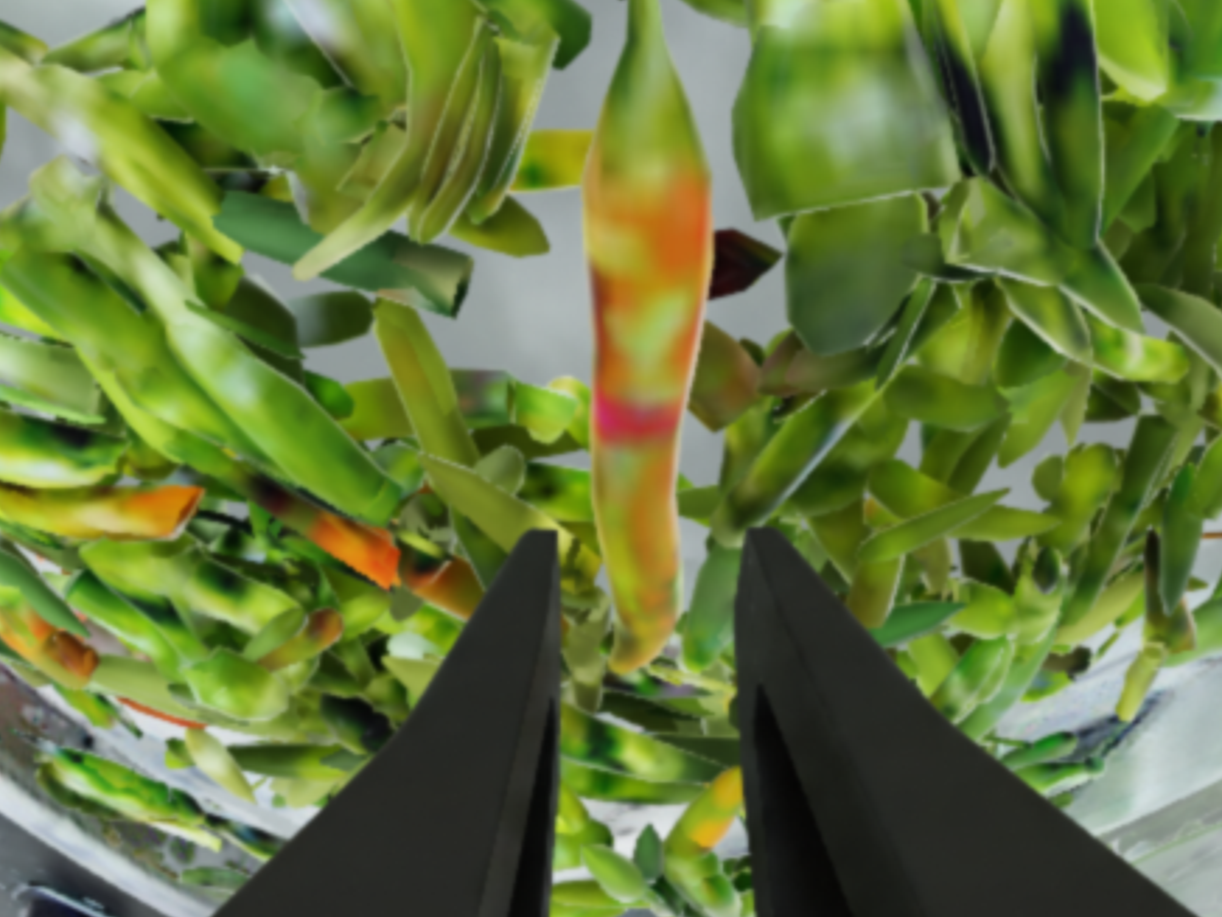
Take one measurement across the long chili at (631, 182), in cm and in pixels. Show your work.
True size ≈ 1.1 cm
Opposite edges: (580, 182), (711, 182)
Size in the image = 711 − 580 = 131 px
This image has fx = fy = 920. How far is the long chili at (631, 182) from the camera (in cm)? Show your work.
Distance = focal length × true size / size in the image = 920 × 1.1 / 131 = 7.7 cm
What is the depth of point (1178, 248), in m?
0.10
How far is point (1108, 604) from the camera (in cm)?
13.3
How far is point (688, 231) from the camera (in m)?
0.08
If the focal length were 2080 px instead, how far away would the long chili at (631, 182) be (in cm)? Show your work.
Distance = focal length × true size / size in the image = 2080 × 1.1 / 131 = 17.5 cm
